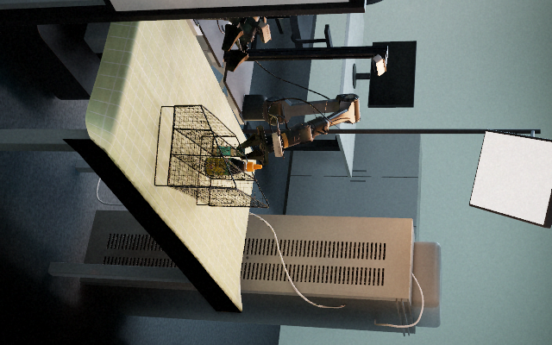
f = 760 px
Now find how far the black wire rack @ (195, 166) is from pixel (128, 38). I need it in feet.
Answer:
Best guess: 1.5ft.
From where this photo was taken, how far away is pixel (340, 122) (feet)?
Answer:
It's 8.7ft away.
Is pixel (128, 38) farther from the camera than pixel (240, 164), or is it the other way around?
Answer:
pixel (240, 164)
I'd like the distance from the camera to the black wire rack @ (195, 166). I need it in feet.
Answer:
Looks like 7.3ft.
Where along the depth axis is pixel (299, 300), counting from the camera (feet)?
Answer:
It's roughly 10.1ft from the lens.
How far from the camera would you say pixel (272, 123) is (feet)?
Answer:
Estimated at 9.2ft.
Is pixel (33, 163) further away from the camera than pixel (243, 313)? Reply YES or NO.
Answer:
NO.
